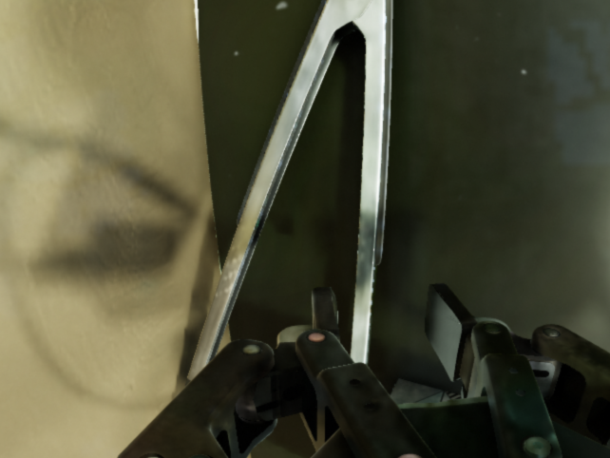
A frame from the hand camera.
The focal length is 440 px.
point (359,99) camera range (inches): 7.4
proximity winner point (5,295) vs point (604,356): point (604,356)
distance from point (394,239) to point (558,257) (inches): 3.0
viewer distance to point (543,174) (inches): 6.5
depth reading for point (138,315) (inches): 8.1
